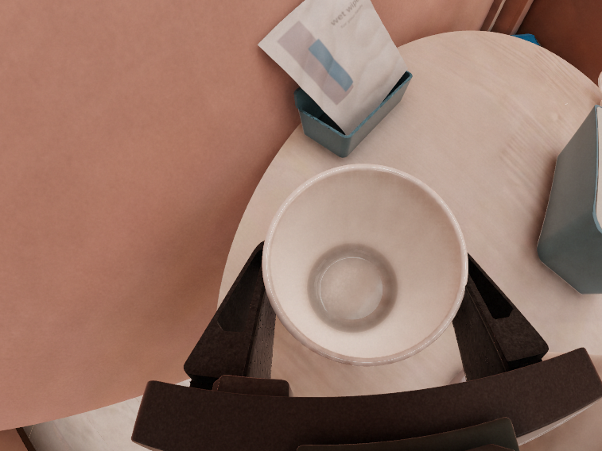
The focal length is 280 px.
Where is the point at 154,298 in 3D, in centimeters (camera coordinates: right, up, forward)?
(-15.2, -7.3, 25.8)

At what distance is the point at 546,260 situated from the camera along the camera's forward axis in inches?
7.30

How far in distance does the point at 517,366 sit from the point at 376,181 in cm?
8.5

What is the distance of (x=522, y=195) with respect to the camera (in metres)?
0.219

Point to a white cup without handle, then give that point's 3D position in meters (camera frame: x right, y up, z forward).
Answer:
(345, 236), at (0.027, -0.007, 0.170)

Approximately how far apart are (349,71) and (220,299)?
8.18 inches

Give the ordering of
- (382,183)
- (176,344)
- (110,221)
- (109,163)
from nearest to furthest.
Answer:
(382,183), (109,163), (110,221), (176,344)

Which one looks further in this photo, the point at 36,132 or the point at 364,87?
the point at 364,87

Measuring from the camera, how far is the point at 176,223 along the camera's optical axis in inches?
8.73

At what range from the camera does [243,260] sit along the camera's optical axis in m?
0.227

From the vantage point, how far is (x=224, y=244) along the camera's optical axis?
0.315m

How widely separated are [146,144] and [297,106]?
0.126m

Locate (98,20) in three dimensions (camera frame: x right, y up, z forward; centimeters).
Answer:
(-9.0, 8.6, 7.6)

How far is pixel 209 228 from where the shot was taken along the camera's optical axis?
0.268 metres

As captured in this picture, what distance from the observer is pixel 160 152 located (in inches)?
6.37

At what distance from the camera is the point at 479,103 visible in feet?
0.850

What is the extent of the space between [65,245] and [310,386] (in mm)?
196

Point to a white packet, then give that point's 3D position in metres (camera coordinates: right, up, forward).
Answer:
(348, 33), at (0.032, 0.146, 0.178)

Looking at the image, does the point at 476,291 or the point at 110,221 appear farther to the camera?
the point at 110,221

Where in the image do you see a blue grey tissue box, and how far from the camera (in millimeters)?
[564,235], 155 millimeters
